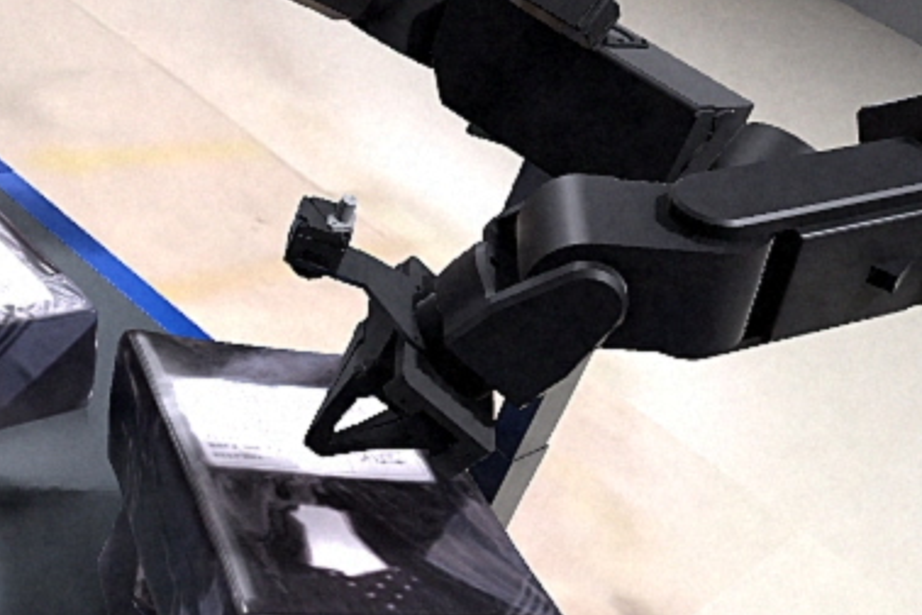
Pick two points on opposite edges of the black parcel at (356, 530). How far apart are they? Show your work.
Actual size ≈ 22.3 cm
Opposite edges: (151, 595), (480, 492)
Apparent size = √((480 - 151)² + (595 - 492)²) = 345 px
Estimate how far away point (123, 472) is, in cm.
84.5
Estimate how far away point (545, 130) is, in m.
1.037
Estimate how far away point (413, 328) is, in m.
0.573
